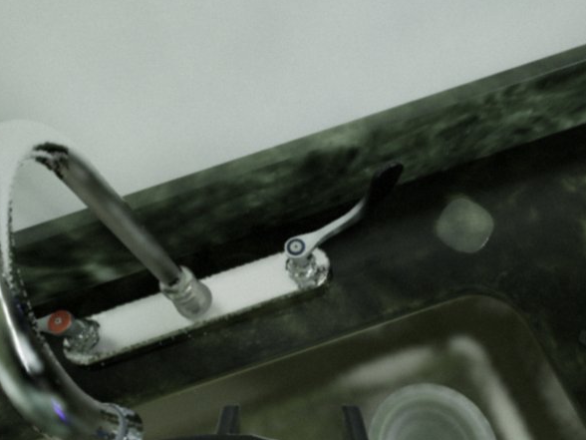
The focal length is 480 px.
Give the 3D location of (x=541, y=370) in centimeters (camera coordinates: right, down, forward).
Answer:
(21.1, 12.8, 40.7)

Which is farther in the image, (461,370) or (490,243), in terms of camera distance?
(461,370)

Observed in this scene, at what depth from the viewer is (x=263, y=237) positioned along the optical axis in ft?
1.561

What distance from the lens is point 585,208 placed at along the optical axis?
44.4 cm

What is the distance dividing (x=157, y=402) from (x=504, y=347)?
335mm

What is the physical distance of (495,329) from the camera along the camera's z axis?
1.533 feet

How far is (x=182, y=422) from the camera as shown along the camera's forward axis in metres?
0.511

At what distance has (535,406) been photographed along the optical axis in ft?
1.444

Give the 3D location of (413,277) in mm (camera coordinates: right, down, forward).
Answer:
(109, 53, 434)

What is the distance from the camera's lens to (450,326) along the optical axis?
507 mm

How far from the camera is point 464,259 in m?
0.436

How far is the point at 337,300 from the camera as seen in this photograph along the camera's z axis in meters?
0.433

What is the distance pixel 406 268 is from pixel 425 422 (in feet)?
0.587

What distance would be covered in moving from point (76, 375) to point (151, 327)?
0.087 metres

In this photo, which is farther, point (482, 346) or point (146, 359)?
point (482, 346)

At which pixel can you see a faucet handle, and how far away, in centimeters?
(315, 238), 39.4 centimeters

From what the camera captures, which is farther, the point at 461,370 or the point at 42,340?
the point at 461,370

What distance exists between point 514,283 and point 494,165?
0.416 ft
